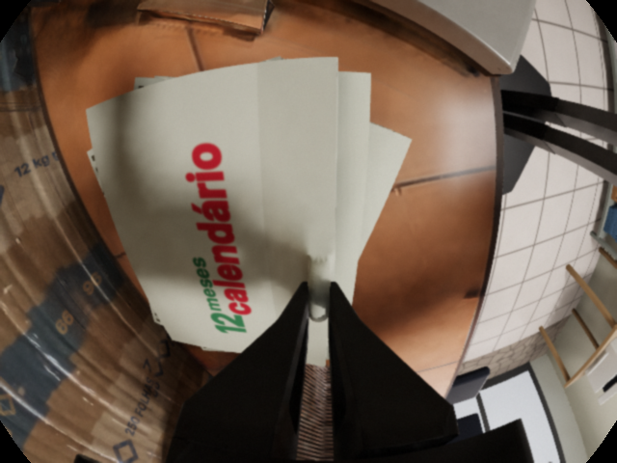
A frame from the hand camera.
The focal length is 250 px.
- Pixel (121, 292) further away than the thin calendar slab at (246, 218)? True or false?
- true
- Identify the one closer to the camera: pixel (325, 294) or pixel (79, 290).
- pixel (325, 294)
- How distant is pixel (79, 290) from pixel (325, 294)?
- 27.2 cm
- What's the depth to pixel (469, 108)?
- 13.4 cm
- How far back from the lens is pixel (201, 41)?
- 12.3 cm
